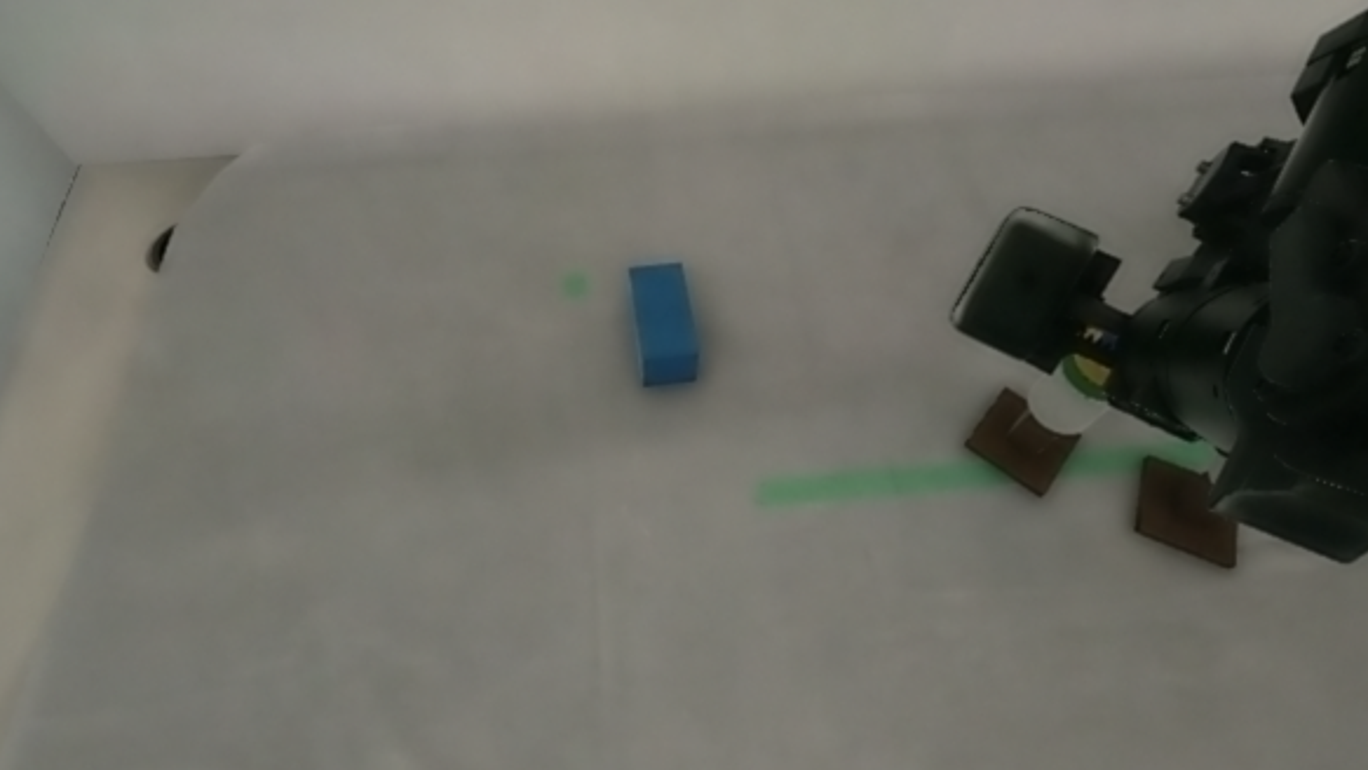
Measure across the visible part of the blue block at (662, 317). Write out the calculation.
True span ≈ 8.9 cm
Edge pixels: (655, 265), (672, 384)
Span in the image = sqrt((672 - 655)^2 + (384 - 265)^2) = 120 px
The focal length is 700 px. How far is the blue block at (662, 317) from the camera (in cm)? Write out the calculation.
Distance = focal length * true span / span in the image = 700 * 8.9 / 120 = 51.9 cm
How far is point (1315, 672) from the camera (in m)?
0.43
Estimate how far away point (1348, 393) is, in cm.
13.5
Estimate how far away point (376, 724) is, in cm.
39.6
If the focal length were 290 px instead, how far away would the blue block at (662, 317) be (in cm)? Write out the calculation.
Distance = focal length * true span / span in the image = 290 * 8.9 / 120 = 21.5 cm
